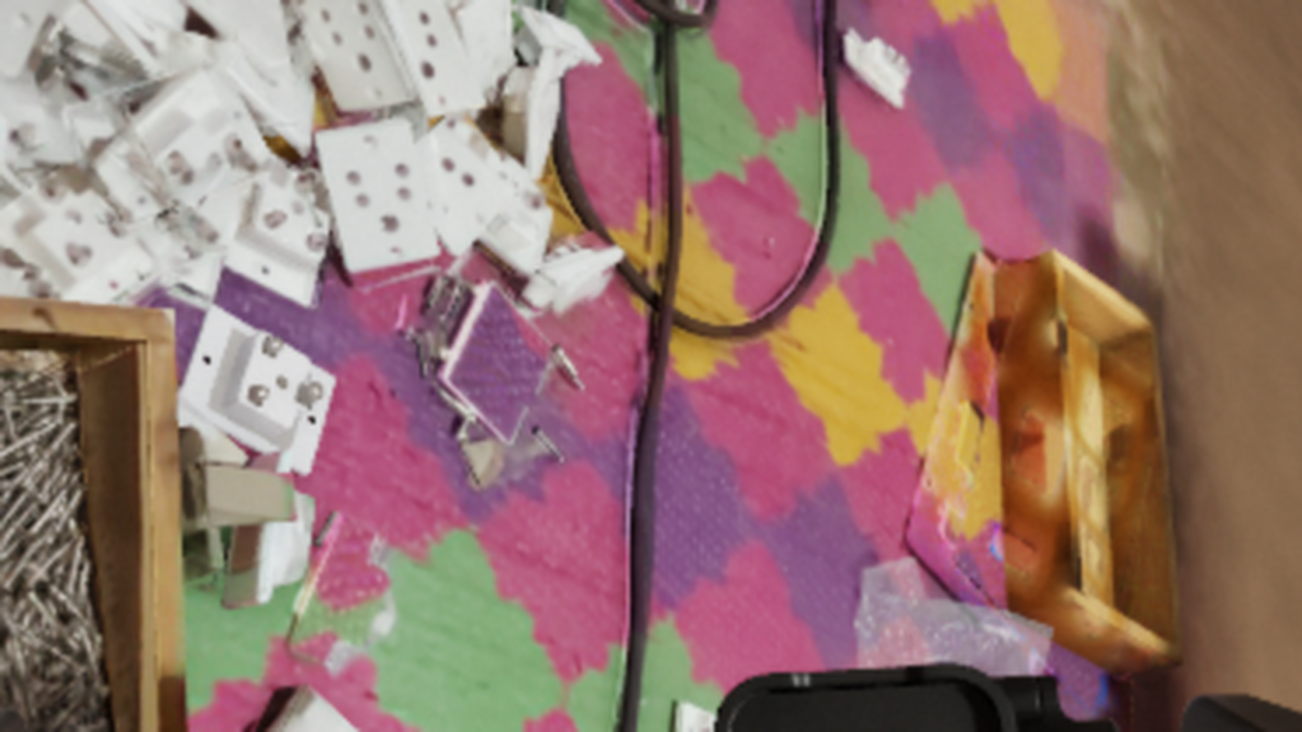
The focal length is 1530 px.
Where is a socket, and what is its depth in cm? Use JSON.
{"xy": [390, 201], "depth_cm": 59.2}
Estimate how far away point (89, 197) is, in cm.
51.2
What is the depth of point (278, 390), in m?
0.557
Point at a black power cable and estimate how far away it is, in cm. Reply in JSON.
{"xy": [635, 639], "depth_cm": 66.6}
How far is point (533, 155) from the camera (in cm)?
67.2
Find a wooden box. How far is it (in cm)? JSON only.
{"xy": [1055, 429], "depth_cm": 90.7}
